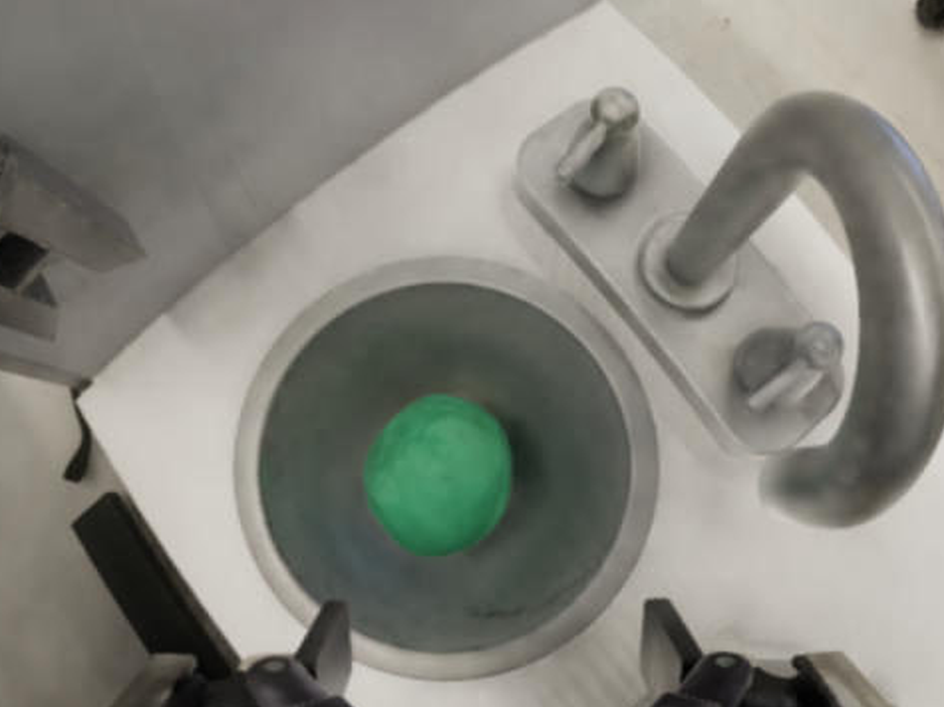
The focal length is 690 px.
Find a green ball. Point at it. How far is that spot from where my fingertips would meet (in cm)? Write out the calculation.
Where the fingertips would meet: at (498, 622), depth ≈ 18.6 cm
Green ball: at (450, 467), depth ≈ 25.9 cm
Ahead = object depth - fingertip depth = 25.9 - 18.6 = 7.3 cm
Right of the fingertips ≈ -1.6 cm
Down from the fingertips ≈ -3.9 cm
Total distance = √(ahead² + right² + down²) = √(7.3² + (-1.6)² + (-3.9)²) = 8.4 cm
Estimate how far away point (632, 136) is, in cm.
21.6
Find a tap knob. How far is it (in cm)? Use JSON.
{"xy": [789, 364], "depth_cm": 19.5}
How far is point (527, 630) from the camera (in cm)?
25.4
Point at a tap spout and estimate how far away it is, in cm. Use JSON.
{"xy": [901, 402], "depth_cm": 10.2}
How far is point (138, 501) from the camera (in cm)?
26.6
